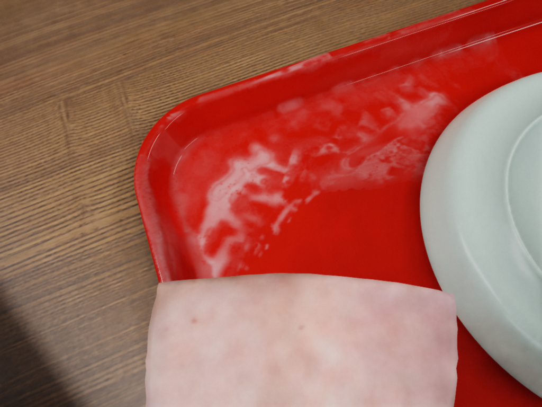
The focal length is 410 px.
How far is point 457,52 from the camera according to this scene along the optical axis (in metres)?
0.247

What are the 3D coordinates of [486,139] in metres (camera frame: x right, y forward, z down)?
(0.104, 0.196, -0.031)

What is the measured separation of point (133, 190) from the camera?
22.2 cm

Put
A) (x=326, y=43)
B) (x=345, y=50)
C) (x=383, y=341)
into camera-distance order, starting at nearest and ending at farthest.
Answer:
(x=383, y=341) → (x=345, y=50) → (x=326, y=43)

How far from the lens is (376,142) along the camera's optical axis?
22.4cm

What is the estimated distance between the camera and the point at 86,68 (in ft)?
0.850

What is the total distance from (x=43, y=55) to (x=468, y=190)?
268 millimetres

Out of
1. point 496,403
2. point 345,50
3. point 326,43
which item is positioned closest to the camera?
point 496,403

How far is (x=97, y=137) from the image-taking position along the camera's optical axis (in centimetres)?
23.7

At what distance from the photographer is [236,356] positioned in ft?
0.232

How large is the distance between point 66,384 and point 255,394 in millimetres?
155

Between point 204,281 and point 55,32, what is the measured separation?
0.269 meters

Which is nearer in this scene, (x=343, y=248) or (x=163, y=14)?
(x=343, y=248)

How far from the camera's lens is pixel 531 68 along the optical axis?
24.0 cm

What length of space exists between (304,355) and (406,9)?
0.264 m

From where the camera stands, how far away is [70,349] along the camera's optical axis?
190 mm

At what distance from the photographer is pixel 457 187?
187 millimetres

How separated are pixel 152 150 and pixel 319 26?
0.457ft

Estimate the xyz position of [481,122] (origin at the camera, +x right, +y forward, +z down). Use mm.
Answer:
(104, 200, -40)

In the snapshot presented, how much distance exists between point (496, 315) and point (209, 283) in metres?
0.141

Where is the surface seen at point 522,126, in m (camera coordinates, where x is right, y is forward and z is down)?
(0.122, 0.198, -0.038)

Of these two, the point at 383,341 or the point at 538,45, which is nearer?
the point at 383,341

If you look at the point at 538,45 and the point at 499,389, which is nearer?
the point at 499,389
